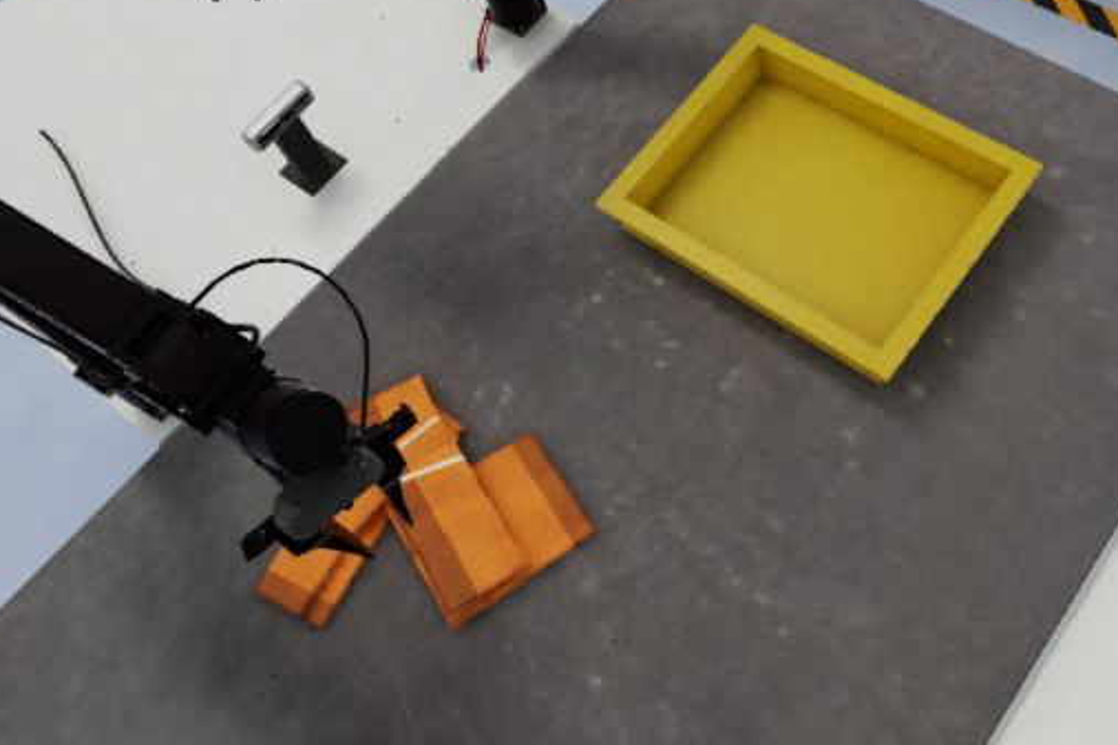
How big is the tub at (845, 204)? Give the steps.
Physical size ≈ 35.6 cm
Opposite edges: (680, 104), (963, 276)
Apparent size = √((963 - 680)² + (276 - 104)²) = 331 px
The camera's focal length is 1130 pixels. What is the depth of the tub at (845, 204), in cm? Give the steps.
Depth = focal length × physical size / apparent size = 1130 × 35.6 / 331 = 121.5 cm
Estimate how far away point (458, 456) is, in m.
1.102
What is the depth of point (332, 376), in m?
1.190
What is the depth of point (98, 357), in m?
1.053
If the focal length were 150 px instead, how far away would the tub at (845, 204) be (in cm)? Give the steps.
Depth = focal length × physical size / apparent size = 150 × 35.6 / 331 = 16.1 cm
